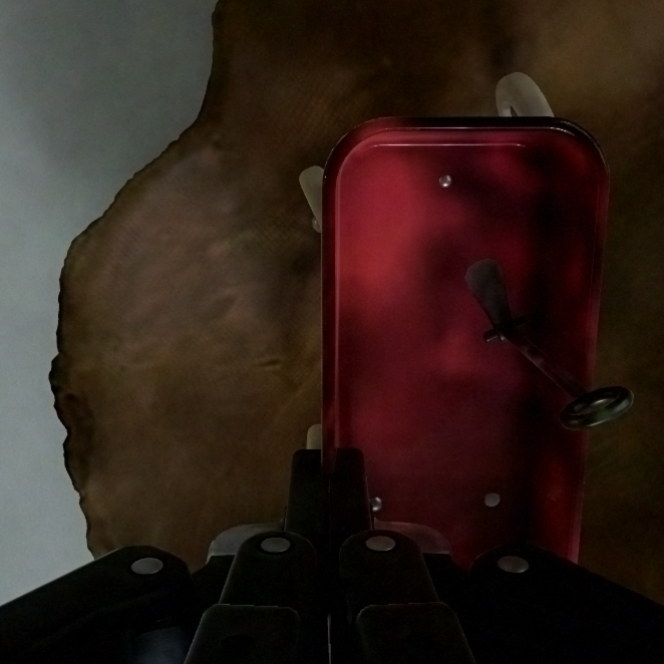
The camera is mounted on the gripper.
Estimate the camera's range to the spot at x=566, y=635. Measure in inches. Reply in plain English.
The depth of the spot at x=566, y=635 is 4.6 inches.
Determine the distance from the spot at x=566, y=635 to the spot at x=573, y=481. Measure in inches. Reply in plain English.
Going straight from the spot at x=566, y=635 to the spot at x=573, y=481 covers 2.1 inches.
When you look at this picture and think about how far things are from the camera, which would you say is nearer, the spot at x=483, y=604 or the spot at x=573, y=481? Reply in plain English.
Between the spot at x=483, y=604 and the spot at x=573, y=481, the one that comes first in depth is the spot at x=483, y=604.
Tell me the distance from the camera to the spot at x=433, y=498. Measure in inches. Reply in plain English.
The z-distance from the camera to the spot at x=433, y=498 is 7.3 inches.
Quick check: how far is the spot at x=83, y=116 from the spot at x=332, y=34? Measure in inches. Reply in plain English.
The distance from the spot at x=83, y=116 to the spot at x=332, y=34 is 3.2 inches.
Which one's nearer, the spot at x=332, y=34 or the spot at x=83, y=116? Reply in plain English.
Between the spot at x=332, y=34 and the spot at x=83, y=116, the one more in the foreground is the spot at x=332, y=34.
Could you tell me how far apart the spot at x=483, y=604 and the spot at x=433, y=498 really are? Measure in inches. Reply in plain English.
The straight-line distance between the spot at x=483, y=604 and the spot at x=433, y=498 is 2.4 inches.
